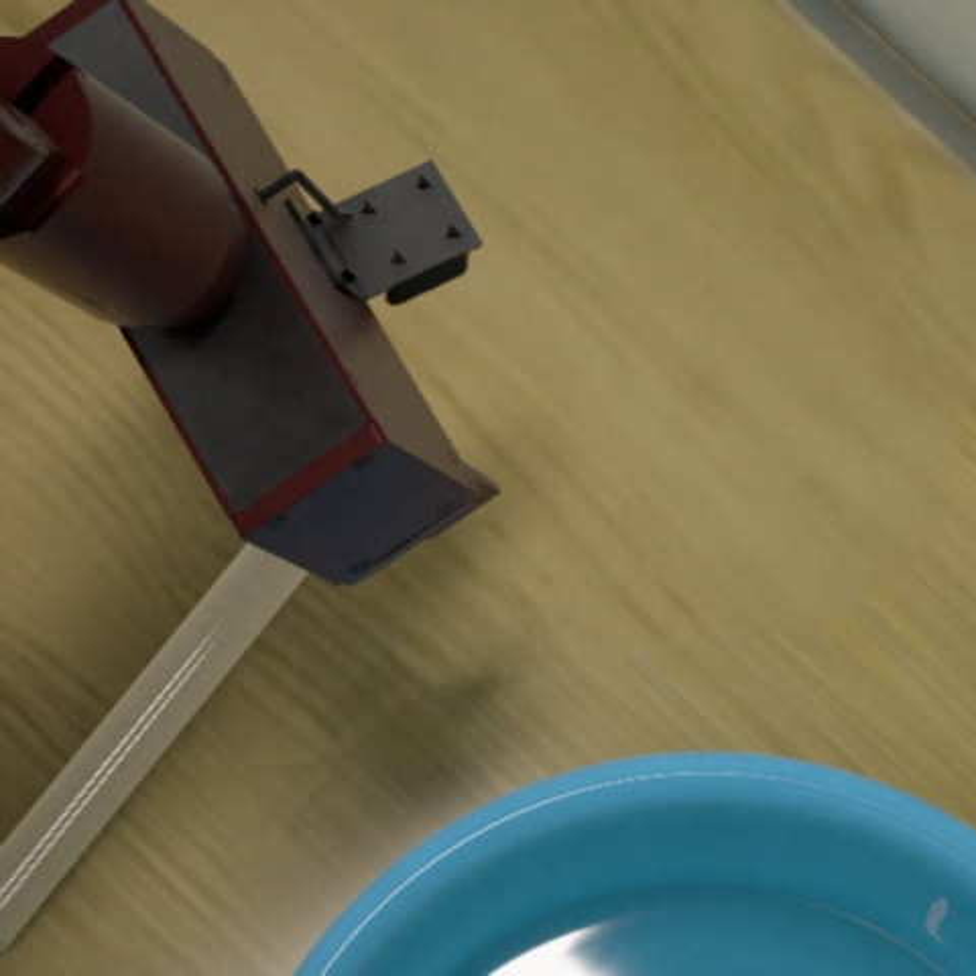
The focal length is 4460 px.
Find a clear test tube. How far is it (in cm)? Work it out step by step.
Pixel: (39, 873)
Edges: (103, 719), (156, 762)
Size in pixels = sqrt((156 - 103)**2 + (762 - 719)**2) = 68 px
Actual size ~ 2.0 cm
Distance from the camera = focal length * actual size / size in pixels = 4460 * 2.0 / 68 = 131.2 cm
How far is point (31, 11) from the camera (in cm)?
138.5
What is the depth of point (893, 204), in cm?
138.5
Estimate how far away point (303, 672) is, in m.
1.329
